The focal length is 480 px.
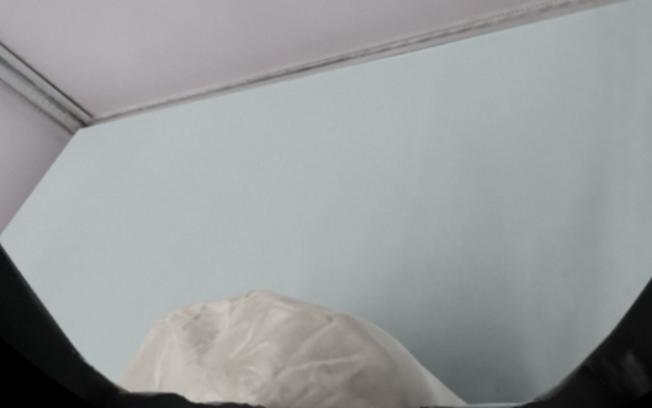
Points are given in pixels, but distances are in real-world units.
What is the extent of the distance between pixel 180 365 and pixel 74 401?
12.3 cm

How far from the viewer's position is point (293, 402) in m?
0.110

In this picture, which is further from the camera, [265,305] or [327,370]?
[265,305]

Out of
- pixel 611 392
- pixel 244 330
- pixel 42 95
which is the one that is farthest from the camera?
pixel 42 95

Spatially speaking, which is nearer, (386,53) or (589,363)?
(589,363)

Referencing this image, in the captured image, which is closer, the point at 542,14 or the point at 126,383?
the point at 126,383

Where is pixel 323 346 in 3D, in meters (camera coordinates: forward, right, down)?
(0.118, -0.001, 0.035)

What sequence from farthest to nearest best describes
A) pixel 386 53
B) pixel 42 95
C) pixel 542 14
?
pixel 42 95, pixel 386 53, pixel 542 14

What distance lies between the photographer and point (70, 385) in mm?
39

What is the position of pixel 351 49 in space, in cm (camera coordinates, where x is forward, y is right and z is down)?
(43.3, 2.4, -14.1)

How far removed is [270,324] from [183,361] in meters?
0.025

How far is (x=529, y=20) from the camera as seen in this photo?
1.091 feet

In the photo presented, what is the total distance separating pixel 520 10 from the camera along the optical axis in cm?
34.4

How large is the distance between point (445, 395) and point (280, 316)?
51mm

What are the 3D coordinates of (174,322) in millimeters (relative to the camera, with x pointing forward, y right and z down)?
(145, -45, 35)

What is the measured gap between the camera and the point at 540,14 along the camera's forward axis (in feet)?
1.083

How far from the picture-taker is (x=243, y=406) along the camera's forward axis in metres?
0.086

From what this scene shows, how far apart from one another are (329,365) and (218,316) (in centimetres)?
4.4

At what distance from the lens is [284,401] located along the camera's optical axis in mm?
111

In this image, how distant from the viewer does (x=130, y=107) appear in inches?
25.07

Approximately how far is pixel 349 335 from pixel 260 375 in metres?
0.024

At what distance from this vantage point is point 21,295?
0.109 feet
